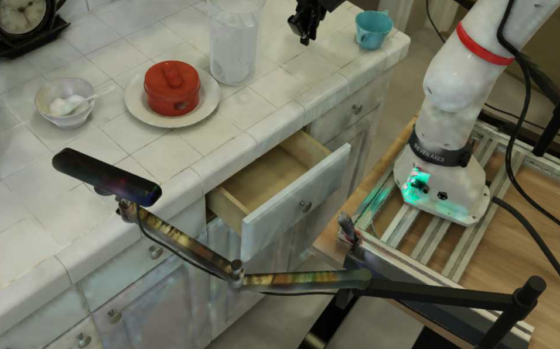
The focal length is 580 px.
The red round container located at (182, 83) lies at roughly 4.1 feet from the camera.
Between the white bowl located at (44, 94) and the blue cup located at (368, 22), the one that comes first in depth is the white bowl.
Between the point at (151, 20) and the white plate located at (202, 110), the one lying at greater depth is the point at (151, 20).
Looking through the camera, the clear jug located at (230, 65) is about 4.3 feet away.
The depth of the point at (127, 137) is 4.1 feet.
